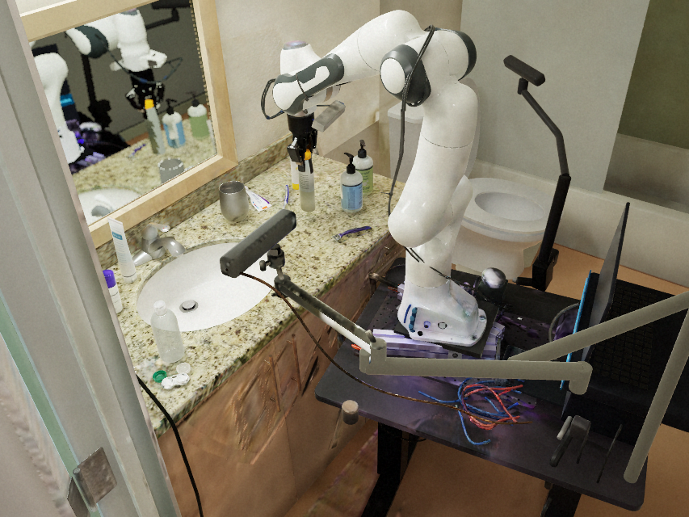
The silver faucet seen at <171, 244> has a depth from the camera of 1.74m.
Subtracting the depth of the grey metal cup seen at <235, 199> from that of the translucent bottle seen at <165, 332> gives -0.47m.
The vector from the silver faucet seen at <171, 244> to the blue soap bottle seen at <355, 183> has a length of 0.57m.
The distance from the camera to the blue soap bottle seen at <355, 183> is 1.92m.
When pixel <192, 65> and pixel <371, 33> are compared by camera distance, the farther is pixel <192, 65>.
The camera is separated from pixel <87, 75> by 1.56m.
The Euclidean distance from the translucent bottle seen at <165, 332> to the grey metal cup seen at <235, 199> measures 0.59m.
